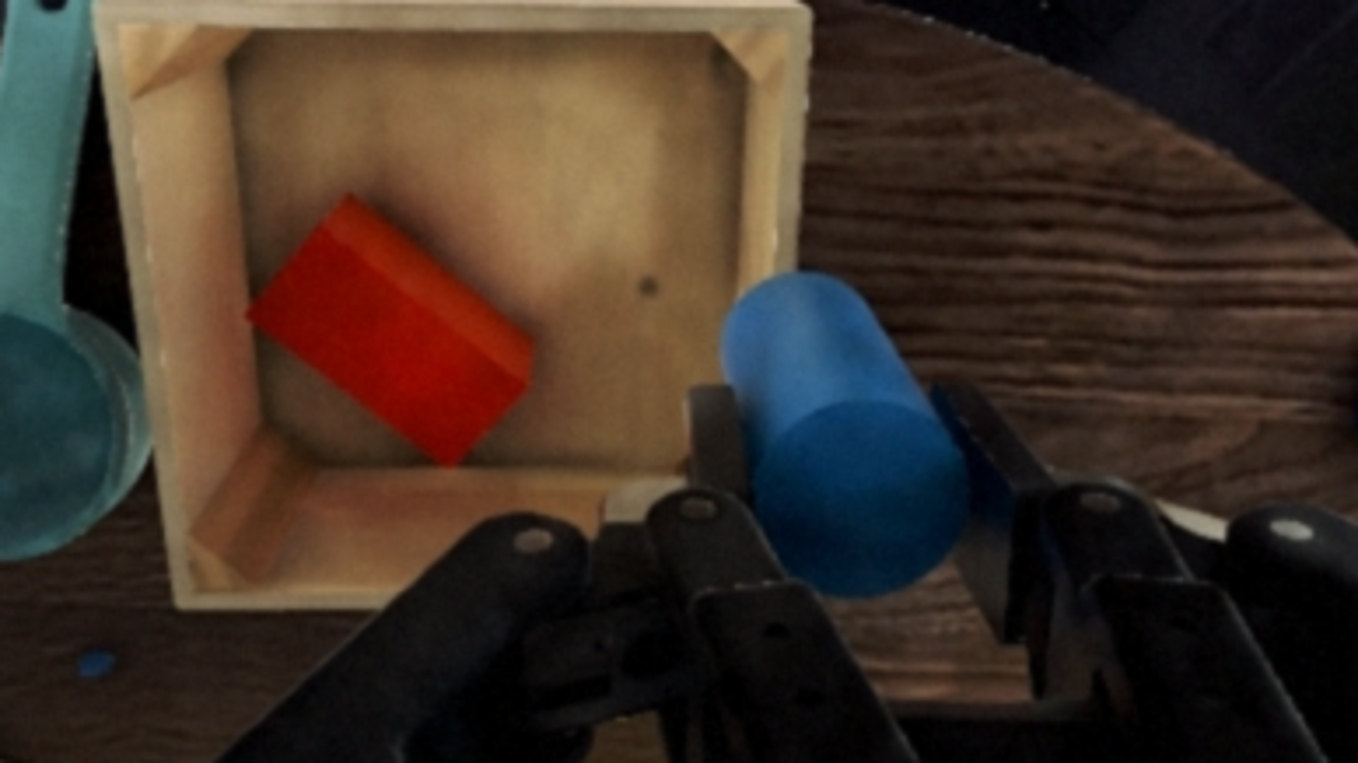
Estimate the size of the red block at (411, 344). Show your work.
Actual size ≈ 5.9 cm
Edge pixels: (295, 252), (500, 416)
Size in the image = √((500 − 295)² + (416 − 252)²) = 263 px
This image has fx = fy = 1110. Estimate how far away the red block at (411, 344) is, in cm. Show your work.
Depth = focal length × actual size / size in the image = 1110 × 5.9 / 263 = 24.9 cm
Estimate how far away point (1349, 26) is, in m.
1.303
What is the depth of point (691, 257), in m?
0.278
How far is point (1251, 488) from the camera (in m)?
0.312
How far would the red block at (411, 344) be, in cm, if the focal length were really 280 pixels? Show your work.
Depth = focal length × actual size / size in the image = 280 × 5.9 / 263 = 6.3 cm
